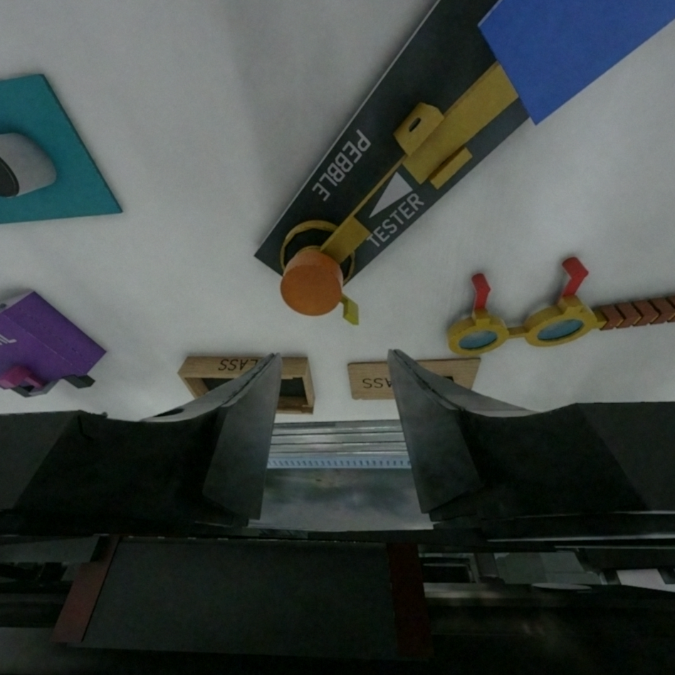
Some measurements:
Measured against the claw, the lorgnette @ (668, 305) lies right.
The gap from the gripper tips to the purple case @ (30, 332) is around 0.304 meters.
For the fingertips to be even with the pebble tester @ (469, 65), the arm must advance 0.097 meters.
